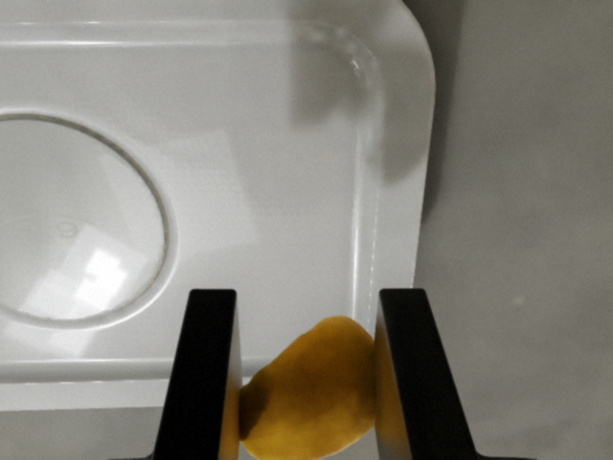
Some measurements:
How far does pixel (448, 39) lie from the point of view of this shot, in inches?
About 5.6 inches.

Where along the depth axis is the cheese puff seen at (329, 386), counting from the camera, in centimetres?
About 8.6 centimetres.

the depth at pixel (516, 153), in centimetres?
About 15.8 centimetres.

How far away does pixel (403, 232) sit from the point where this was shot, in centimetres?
About 13.1 centimetres.

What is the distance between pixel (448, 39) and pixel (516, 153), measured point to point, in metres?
About 0.036 metres.

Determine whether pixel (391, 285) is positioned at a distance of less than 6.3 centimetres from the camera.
No.

